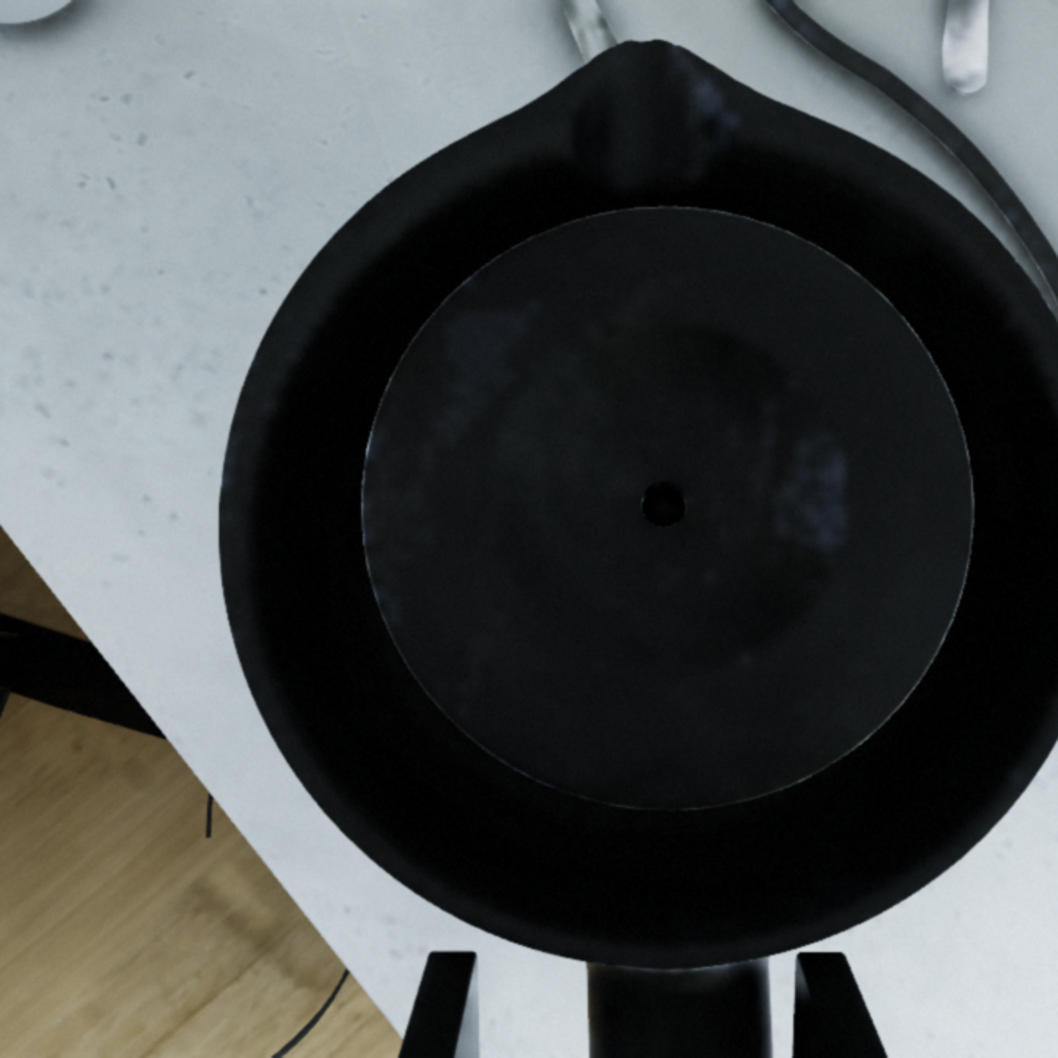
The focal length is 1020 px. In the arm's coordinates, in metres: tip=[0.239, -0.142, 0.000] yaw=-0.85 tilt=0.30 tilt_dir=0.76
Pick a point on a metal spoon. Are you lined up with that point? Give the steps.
Metal spoon: pixel (963, 50)
Where the gripper would land: (636, 980)
Error right in the image ≈ 0.114 m
Error up in the image ≈ 0.258 m
Image right, in the arm's axes = (cos(yaw), sin(yaw)) = (cos(-0.85), sin(-0.85)) = (0.660, -0.751)
Image up, in the arm's axes = (-sin(yaw), cos(yaw)) = (0.751, 0.660)
Move = error right * image right + error up * image up = 0.114 * (0.660, -0.751) + 0.258 * (0.751, 0.660) = (0.269, 0.085) m
Goal = tip + move = (0.239, -0.142) + (0.269, 0.085) = (0.508, -0.057) m
Length of the move = sqrt(0.269^2 + 0.085^2) = 0.282 m
Lined up (within 0.02 m)? 0.282 >= 0.02, so no
